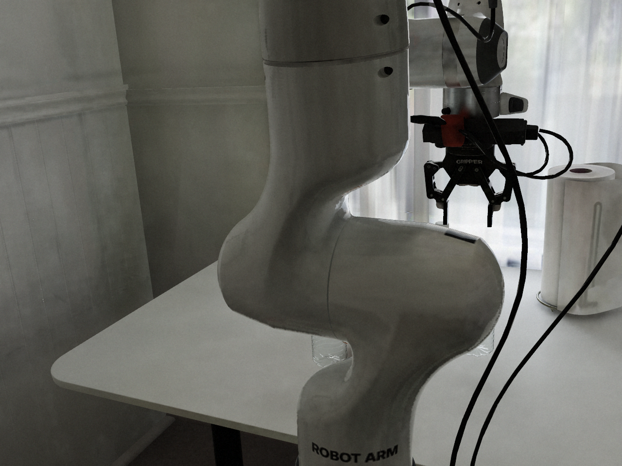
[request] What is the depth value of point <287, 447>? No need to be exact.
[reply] From where the picture was taken, point <287, 447> is about 203 cm away.
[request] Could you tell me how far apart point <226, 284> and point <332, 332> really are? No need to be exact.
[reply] A string stretched from point <226, 284> to point <332, 332> would measure 10 cm.
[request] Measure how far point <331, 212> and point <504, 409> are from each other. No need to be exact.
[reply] Point <504, 409> lies at a distance from point <331, 212> of about 59 cm.
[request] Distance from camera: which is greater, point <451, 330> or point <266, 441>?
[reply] Of point <451, 330> and point <266, 441>, the one sitting further away is point <266, 441>.
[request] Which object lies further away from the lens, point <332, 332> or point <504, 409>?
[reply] Comparing point <332, 332> with point <504, 409>, the object at greater depth is point <504, 409>.
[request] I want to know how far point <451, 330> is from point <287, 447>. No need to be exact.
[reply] The vector from point <451, 330> to point <287, 447> has a length of 172 cm.
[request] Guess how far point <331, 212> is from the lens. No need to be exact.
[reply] The camera is separated from point <331, 212> by 49 cm.
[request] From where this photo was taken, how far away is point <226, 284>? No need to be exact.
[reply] Judging by eye, point <226, 284> is 53 cm from the camera.
